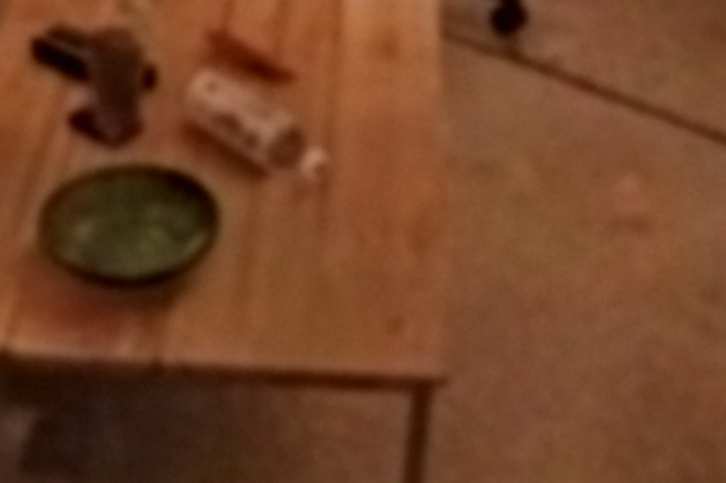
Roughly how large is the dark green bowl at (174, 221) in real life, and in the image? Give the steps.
Actual size ≈ 19.0 cm
Opposite edges: (37, 229), (218, 229)
Size in pixels = 218 - 37 = 181 px
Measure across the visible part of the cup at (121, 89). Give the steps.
Actual size ≈ 12.7 cm
Opposite edges: (111, 26), (128, 131)
Size in pixels = √((128 - 111)² + (131 - 26)²) = 106 px
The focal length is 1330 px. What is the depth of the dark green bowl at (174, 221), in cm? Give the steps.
Depth = focal length × actual size / size in pixels = 1330 × 19.0 / 181 = 139.6 cm
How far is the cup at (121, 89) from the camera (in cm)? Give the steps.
Depth = focal length × actual size / size in pixels = 1330 × 12.7 / 106 = 159.3 cm
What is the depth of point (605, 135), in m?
2.497
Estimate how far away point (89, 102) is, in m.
1.659
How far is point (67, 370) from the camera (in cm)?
145.2
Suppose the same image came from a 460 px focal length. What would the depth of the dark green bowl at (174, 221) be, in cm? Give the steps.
Depth = focal length × actual size / size in pixels = 460 × 19.0 / 181 = 48.3 cm
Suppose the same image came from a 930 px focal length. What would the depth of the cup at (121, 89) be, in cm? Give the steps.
Depth = focal length × actual size / size in pixels = 930 × 12.7 / 106 = 111.4 cm
